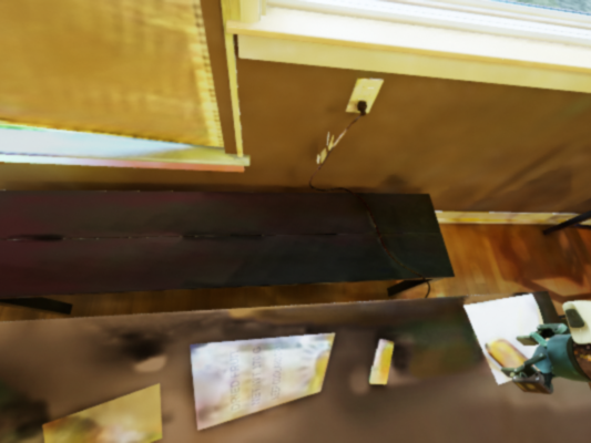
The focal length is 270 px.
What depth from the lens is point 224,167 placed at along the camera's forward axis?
1.056 meters

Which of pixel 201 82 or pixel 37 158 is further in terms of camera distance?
pixel 37 158

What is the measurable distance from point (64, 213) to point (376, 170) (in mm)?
1135

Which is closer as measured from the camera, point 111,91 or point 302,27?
point 302,27

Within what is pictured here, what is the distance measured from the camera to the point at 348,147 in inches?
39.52

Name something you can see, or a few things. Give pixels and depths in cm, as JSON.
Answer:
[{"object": "small rectangular block", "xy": [378, 370], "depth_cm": 55.3}, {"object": "wall socket", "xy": [365, 92], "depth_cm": 77.6}, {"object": "white paper towel", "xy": [511, 310], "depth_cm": 64.7}, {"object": "snack packet", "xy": [243, 387], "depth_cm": 49.5}]

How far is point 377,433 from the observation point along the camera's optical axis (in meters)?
0.514

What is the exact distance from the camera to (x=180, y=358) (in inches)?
20.77

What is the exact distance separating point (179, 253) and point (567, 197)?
1.943 m

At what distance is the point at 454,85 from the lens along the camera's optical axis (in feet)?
2.538

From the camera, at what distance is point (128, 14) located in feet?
1.958

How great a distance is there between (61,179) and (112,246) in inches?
19.32

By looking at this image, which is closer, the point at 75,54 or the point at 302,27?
the point at 302,27

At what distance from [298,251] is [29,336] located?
0.675 meters

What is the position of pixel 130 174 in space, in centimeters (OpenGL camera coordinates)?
(-65.6, 18.8, -110.0)

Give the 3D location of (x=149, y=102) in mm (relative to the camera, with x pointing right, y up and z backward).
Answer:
(-426, 348, -806)

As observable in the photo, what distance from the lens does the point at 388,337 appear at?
0.590 meters

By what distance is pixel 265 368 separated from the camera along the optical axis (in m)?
0.509
